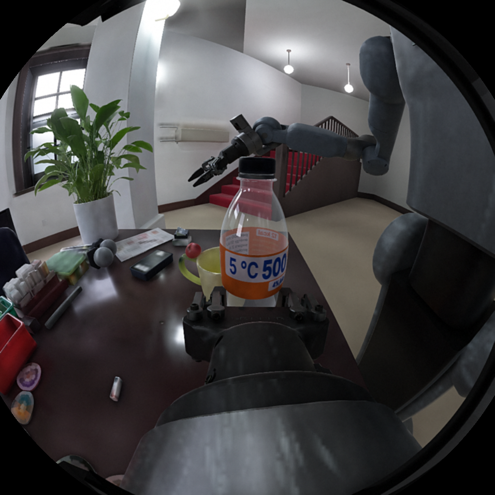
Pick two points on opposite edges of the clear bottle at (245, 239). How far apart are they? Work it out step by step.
Real span ≈ 5.9 cm
Opposite edges: (219, 239), (287, 239)
Span in the image = 287 − 219 = 68 px
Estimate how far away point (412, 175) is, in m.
0.16
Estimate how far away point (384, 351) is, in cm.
24.6
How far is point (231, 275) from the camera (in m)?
0.17
